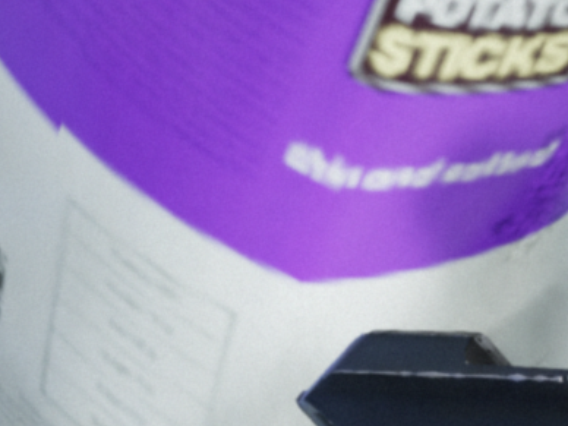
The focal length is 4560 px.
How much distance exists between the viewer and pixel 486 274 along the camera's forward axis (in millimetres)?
753

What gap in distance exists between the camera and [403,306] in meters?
0.75

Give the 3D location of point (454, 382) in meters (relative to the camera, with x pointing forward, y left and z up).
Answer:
(0.511, -0.019, -0.019)

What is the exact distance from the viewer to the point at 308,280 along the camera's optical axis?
2.421 ft

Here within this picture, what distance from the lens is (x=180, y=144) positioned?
0.74 meters

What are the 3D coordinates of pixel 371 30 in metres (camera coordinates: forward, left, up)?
(0.716, -0.014, 0.029)

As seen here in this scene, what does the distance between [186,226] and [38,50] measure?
0.04 metres

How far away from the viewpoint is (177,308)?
0.76m

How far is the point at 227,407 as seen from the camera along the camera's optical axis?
76.0cm

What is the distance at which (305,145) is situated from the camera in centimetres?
72.8

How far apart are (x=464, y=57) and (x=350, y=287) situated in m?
0.05

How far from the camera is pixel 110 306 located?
0.77m

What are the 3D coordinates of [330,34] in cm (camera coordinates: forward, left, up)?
(72.0, -0.7, 2.8)

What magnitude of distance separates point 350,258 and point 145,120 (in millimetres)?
42

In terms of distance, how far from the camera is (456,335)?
51.8 centimetres

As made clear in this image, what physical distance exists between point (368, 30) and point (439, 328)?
64mm
